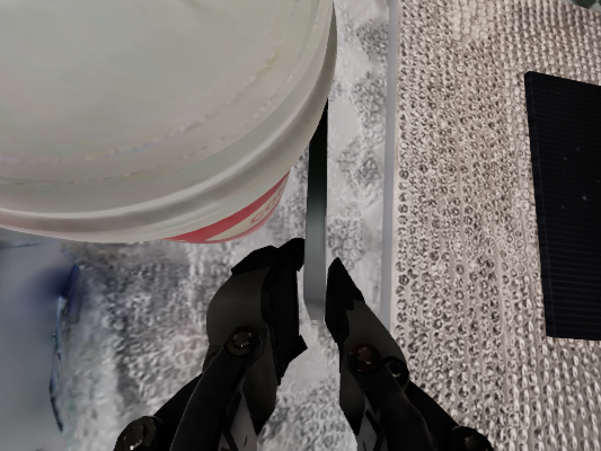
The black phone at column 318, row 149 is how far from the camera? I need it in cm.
9.8 cm
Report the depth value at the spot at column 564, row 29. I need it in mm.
199 mm
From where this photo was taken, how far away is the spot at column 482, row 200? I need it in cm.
16.3 cm
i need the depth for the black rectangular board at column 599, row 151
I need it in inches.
6.9 in
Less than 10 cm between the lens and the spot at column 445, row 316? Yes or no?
No
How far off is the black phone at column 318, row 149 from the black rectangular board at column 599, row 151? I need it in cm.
21.6 cm
